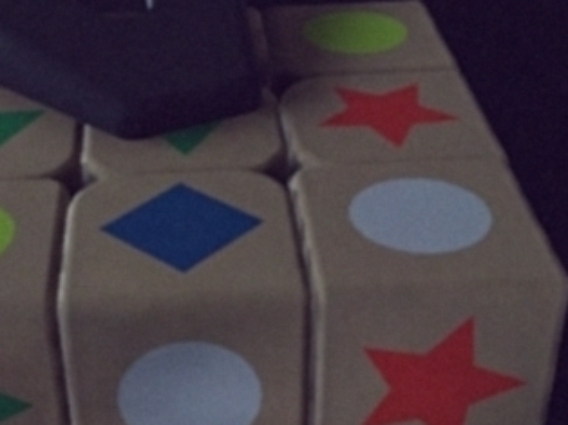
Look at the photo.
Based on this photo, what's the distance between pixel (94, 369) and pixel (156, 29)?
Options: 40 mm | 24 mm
40 mm
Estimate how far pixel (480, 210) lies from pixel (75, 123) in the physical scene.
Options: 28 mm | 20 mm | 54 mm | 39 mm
39 mm
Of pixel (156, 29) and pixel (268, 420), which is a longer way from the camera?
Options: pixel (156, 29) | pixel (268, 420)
pixel (156, 29)
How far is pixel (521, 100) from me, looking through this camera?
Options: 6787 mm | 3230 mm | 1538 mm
1538 mm
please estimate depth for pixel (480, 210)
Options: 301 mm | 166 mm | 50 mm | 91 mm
91 mm
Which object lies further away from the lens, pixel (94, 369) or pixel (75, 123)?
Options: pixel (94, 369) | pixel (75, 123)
pixel (75, 123)
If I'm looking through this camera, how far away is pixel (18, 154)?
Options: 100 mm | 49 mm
100 mm
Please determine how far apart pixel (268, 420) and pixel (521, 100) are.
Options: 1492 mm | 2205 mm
1492 mm
